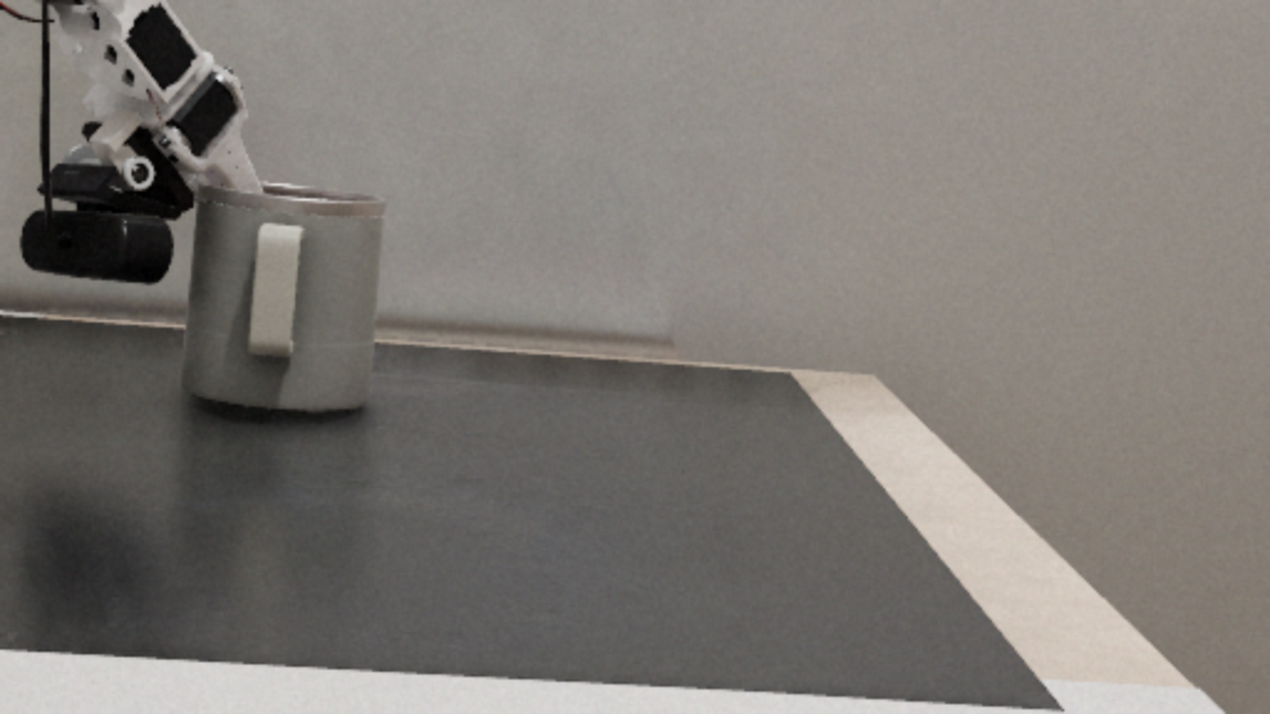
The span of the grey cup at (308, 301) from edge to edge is 3 inches.
